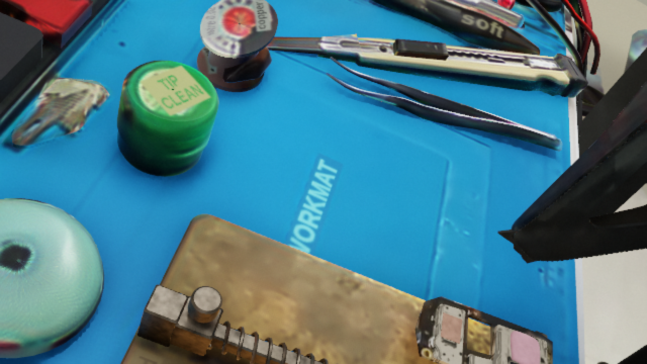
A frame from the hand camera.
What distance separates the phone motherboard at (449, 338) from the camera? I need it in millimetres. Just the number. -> 186
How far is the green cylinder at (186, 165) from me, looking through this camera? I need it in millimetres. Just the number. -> 210
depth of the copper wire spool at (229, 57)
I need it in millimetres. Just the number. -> 233
